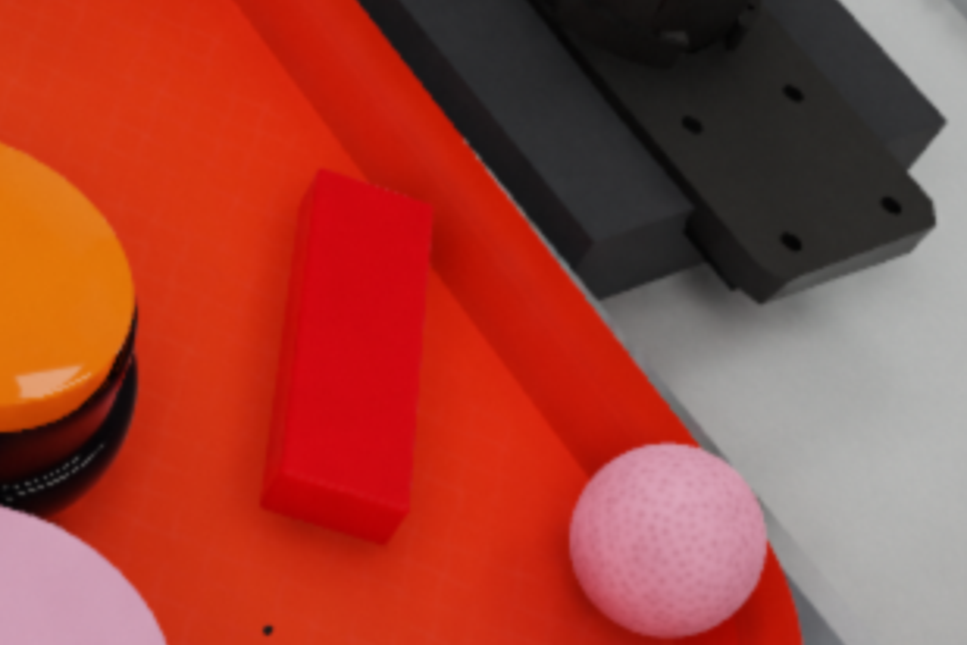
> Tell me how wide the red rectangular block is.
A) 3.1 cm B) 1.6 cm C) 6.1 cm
A)
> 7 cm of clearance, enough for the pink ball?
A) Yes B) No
A)
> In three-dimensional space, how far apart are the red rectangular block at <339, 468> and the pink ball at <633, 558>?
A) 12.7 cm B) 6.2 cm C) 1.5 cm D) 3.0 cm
B)
